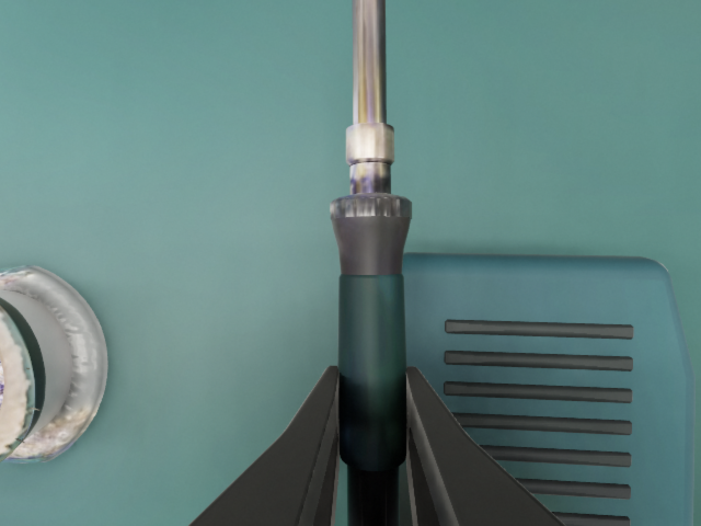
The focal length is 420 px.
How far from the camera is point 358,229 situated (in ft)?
0.321

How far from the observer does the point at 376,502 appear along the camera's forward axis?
0.333 ft

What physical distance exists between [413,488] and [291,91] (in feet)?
0.718

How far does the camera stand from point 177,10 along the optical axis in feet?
0.814

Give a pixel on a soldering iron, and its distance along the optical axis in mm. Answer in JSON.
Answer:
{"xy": [378, 351], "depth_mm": 99}

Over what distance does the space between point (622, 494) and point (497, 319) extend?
0.072 metres

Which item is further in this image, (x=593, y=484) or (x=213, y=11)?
(x=213, y=11)

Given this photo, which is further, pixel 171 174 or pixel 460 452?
pixel 171 174

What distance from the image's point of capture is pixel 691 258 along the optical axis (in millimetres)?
232

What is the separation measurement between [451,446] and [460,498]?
1.3 cm

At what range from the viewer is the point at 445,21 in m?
0.240

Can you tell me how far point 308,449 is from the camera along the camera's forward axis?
0.071 metres

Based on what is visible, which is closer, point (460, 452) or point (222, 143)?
point (460, 452)

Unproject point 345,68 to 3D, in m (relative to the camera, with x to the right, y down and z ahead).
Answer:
(-0.003, -0.113, 0.243)

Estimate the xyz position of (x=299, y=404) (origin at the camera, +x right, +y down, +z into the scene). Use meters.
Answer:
(-0.030, 0.083, 0.243)

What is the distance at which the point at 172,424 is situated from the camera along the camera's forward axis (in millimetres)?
247

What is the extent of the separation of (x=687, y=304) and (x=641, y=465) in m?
0.129

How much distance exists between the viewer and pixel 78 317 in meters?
0.242

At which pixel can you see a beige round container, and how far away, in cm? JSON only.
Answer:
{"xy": [38, 379], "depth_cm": 20.8}
